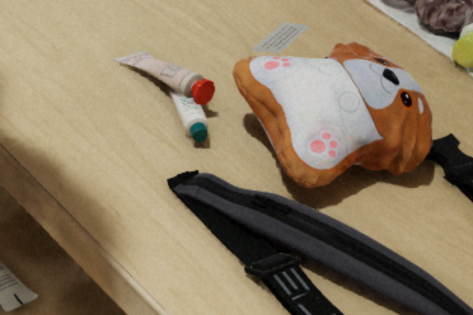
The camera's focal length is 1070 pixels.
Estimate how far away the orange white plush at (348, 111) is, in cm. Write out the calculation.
Physical size: about 11.0 cm
Endpoints: (262, 125), (426, 100)
Apparent size = sqrt((426 - 262)^2 + (125 - 100)^2) = 166 px
Depth = focal length * physical size / apparent size = 1070 * 11.0 / 166 = 70.9 cm
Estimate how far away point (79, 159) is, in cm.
66.4
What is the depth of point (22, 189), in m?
0.654
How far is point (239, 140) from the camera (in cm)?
70.7
